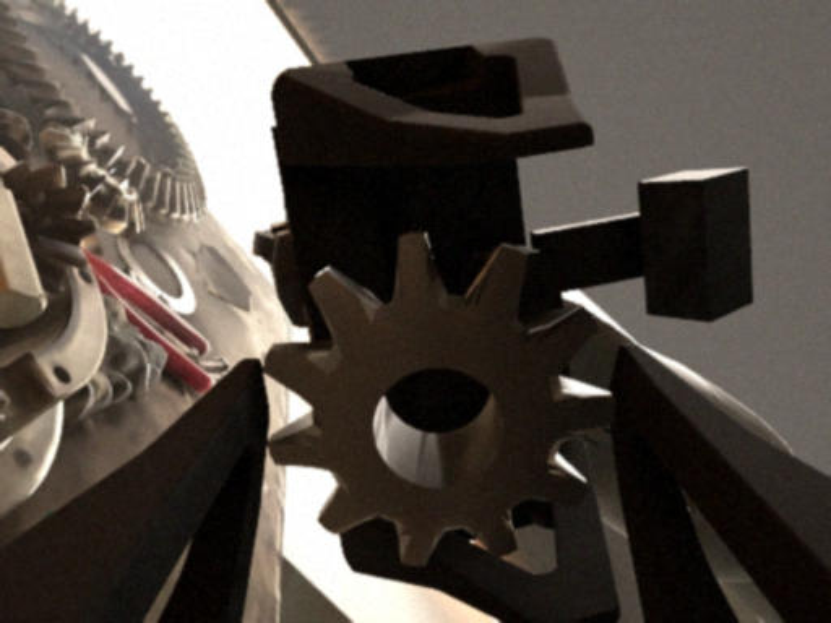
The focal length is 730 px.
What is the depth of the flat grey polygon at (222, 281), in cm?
70.1
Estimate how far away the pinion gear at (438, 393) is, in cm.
12.2
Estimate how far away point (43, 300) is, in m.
0.234
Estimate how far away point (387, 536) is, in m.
0.160
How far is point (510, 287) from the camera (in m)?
0.115
